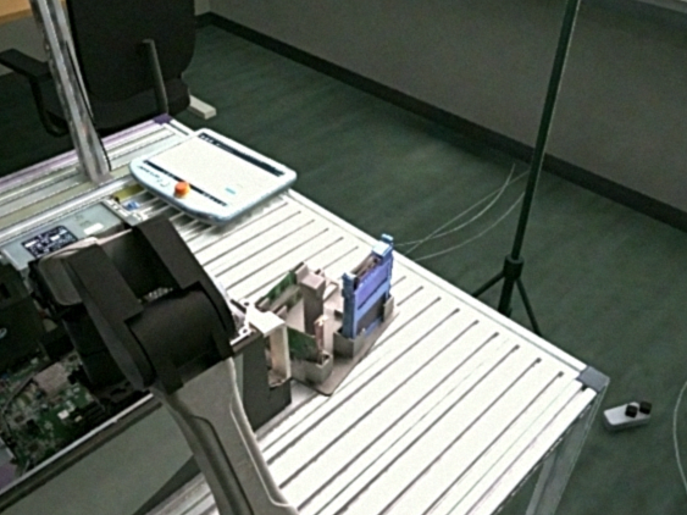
Nearer to camera: the expansion card near 304,344, or point 625,452?
=> the expansion card near 304,344
Find the real distance, not the image one, between the expansion card near 304,344 and point 166,477.
=> 10.3 inches
Range to the pendant near 210,171?
=> 53.9 inches
Let me check the distance from the pendant near 210,171 to the hard drive near 370,281.
=> 21.8 inches
Please compare point 206,366 and point 674,382 and say which is nearer to the camera.
=> point 206,366
How far is the hard drive near 370,281 from where the picture was taken?
=> 37.9 inches
What's the straight distance from point 536,254 over to point 206,366?
=> 85.0 inches
Point 166,477 farther than point 138,244 by?
=> 9.4 inches
